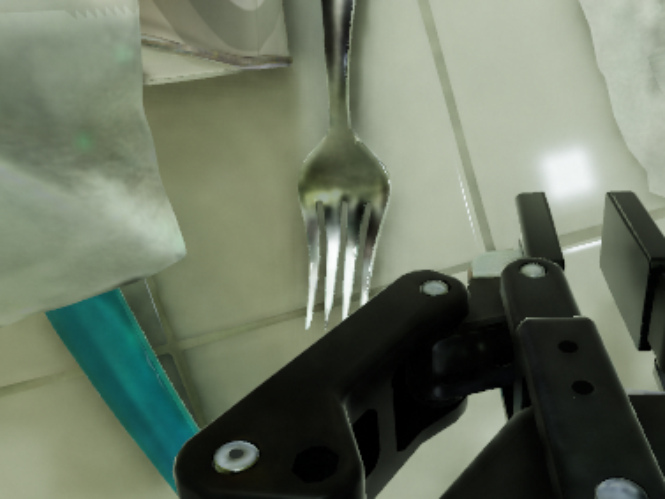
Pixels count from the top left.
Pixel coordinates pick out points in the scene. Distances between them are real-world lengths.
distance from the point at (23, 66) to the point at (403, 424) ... 8.2 cm
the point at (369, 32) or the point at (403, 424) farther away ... The point at (369, 32)
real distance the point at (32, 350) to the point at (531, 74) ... 19.0 cm
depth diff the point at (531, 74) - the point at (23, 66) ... 11.1 cm
